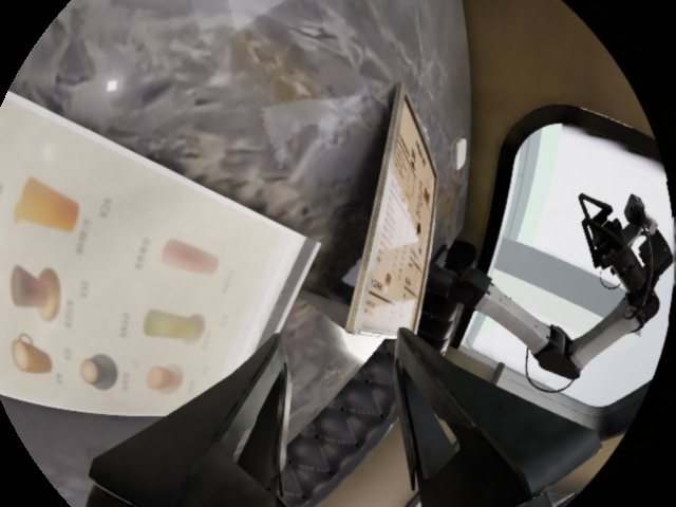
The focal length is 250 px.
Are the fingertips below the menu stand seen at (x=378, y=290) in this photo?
Yes.
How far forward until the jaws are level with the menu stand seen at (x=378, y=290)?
12.9 cm.
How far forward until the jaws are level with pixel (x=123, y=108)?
5.4 cm.
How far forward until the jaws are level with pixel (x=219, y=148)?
10.3 cm.
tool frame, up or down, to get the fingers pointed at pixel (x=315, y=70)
Up.
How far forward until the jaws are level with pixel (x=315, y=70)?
16.2 cm.
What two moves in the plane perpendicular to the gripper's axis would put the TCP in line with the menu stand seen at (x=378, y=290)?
Right 4.3 cm; down 6.0 cm.
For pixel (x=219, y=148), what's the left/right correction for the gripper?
Left 8.1 cm.
